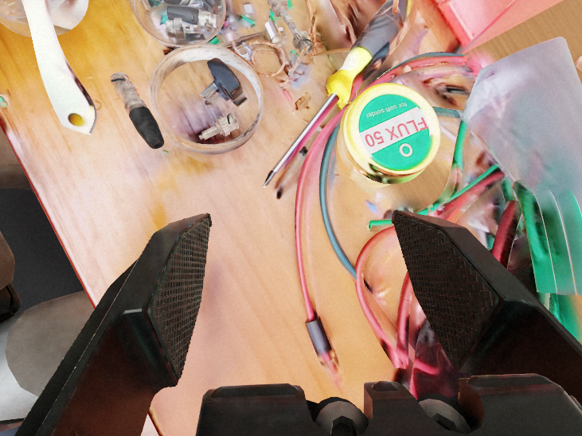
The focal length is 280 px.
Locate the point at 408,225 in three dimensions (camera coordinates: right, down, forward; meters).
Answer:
(0.040, 0.003, 0.095)

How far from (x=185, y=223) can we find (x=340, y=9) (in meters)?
0.246

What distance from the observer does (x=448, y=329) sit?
0.240ft

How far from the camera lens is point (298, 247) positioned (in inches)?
8.30

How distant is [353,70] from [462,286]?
0.206m

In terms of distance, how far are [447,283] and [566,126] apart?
0.218m

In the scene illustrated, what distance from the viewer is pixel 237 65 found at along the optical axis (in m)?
0.223

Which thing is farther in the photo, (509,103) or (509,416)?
(509,103)

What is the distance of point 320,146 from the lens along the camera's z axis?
22.5cm

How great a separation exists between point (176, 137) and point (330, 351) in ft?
0.620

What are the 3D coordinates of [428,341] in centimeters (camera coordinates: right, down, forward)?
(10.5, 9.5, 21.3)

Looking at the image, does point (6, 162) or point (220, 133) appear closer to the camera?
point (220, 133)

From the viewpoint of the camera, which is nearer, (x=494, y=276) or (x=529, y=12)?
(x=494, y=276)

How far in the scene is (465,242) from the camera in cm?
7.1

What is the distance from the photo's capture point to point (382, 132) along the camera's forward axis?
200mm

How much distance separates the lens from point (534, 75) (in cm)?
21.0

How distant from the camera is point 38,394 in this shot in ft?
0.729
